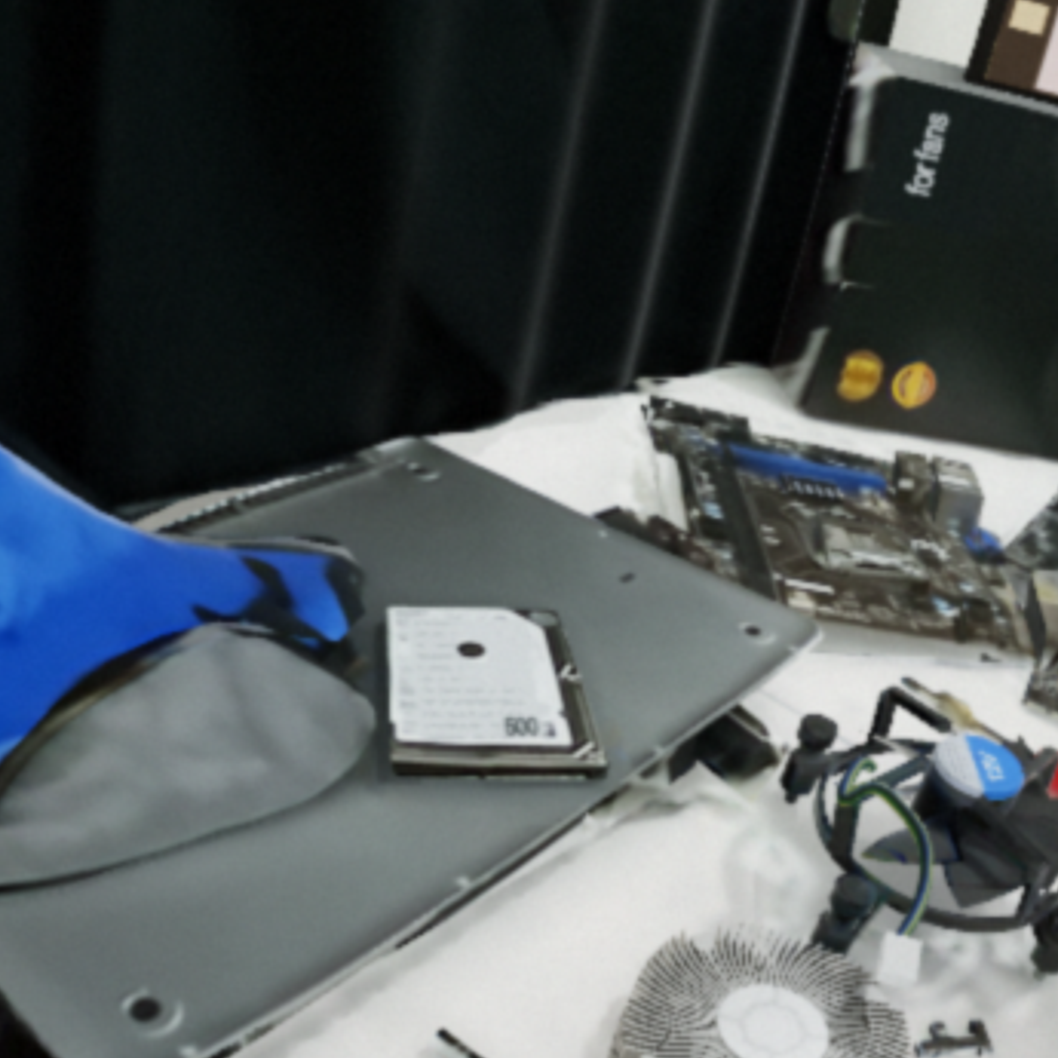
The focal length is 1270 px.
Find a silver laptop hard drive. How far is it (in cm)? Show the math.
Location: (489, 682)
Opposite edges: (390, 693), (585, 693)
Span in pixels = 585 - 390 = 195 px
Real span: about 6.6 cm
Depth = focal length * real span / span in pixels = 1270 * 6.6 / 195 = 43.0 cm
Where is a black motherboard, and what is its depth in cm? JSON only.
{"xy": [884, 535], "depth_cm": 63.1}
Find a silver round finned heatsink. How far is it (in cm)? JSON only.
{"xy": [768, 1047], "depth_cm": 30.7}
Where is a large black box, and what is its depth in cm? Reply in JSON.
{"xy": [970, 213], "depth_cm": 74.8}
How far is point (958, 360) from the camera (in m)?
0.781
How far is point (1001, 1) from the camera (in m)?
0.730
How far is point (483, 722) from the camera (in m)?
0.395
